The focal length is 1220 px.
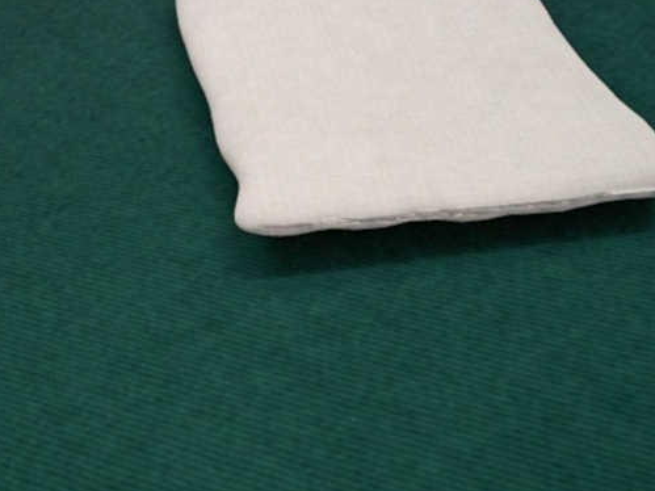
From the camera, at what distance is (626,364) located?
0.408ft

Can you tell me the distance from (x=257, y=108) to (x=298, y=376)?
4.2cm

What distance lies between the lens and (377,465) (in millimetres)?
116

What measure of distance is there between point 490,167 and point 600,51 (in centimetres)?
3.8

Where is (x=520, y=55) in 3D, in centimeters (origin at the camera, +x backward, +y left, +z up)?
(-15.8, -2.4, 2.4)

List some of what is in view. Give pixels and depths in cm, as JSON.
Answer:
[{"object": "white gauze", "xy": [386, 61], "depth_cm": 15.9}]

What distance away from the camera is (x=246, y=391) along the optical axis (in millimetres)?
124

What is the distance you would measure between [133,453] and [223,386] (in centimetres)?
1.2

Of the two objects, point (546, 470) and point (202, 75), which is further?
point (202, 75)

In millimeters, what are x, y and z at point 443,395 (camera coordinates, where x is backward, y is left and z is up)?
(-122, -11, -15)

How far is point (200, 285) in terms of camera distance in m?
0.14

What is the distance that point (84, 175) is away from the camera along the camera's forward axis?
155 mm

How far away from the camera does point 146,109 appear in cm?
16.6

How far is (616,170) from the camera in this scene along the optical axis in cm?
13.7

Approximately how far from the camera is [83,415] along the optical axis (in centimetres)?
12.3

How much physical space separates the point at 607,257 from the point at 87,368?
0.189ft
